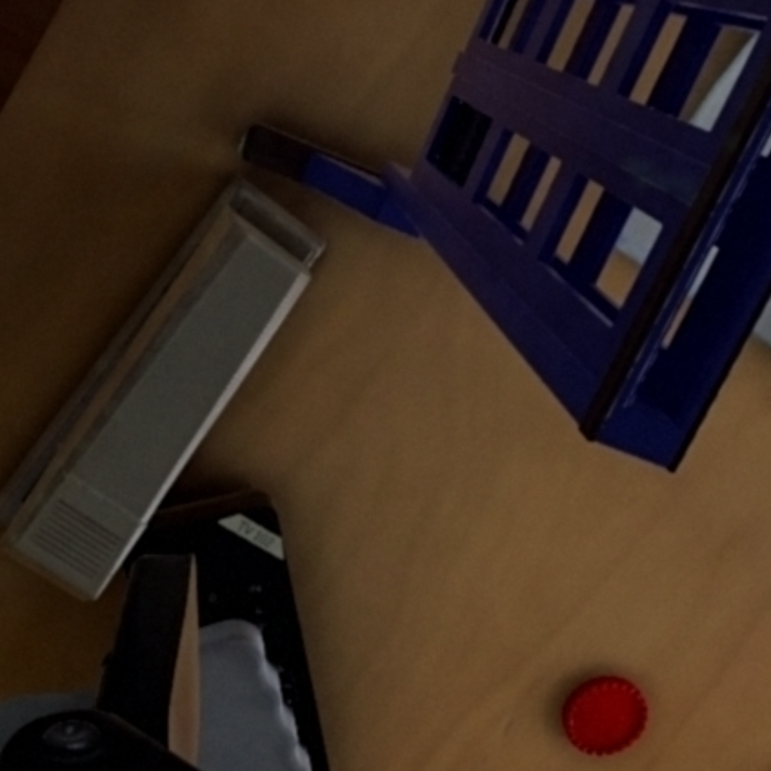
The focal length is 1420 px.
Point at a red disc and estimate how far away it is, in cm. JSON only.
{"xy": [588, 711], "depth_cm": 53.9}
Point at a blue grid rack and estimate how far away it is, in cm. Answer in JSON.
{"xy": [724, 168], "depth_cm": 21.4}
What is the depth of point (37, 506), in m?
0.428
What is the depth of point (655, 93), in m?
0.282
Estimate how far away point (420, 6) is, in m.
0.434
